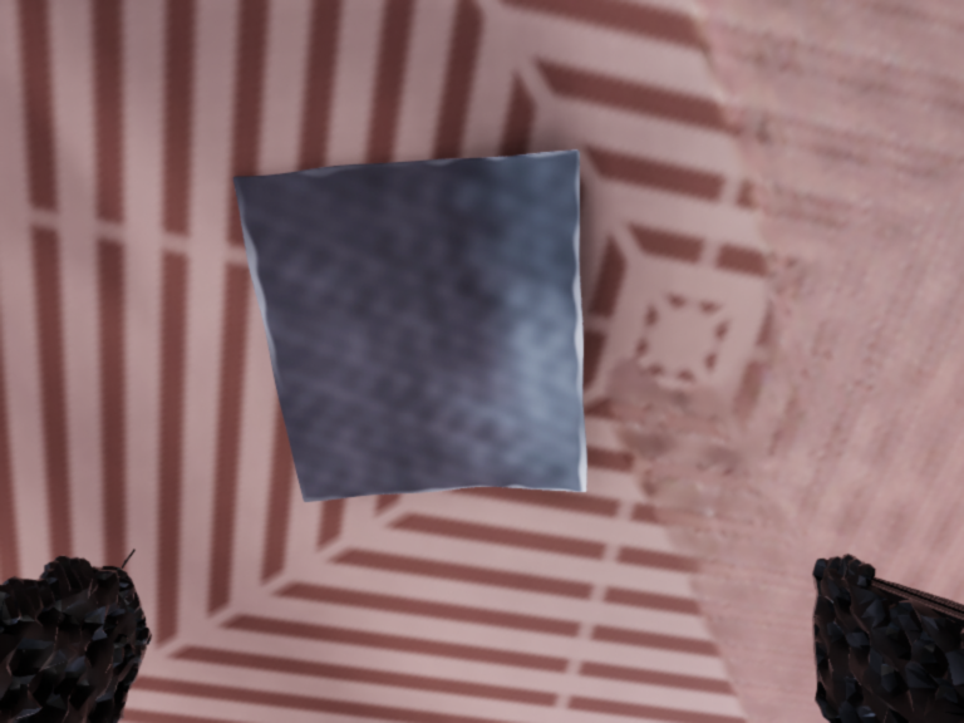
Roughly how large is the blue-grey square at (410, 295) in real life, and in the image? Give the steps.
Real size ≈ 7.5 cm
Opposite edges: (406, 162), (418, 493)
Apparent size = √((418 - 406)² + (493 - 162)²) = 331 px
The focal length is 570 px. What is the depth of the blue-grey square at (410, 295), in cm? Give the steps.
Depth = focal length × real size / apparent size = 570 × 7.5 / 331 = 12.9 cm
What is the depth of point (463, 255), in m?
0.117
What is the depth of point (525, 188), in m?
0.110
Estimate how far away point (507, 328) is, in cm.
12.2
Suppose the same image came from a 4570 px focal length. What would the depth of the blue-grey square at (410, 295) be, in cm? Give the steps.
Depth = focal length × real size / apparent size = 4570 × 7.5 / 331 = 103.5 cm
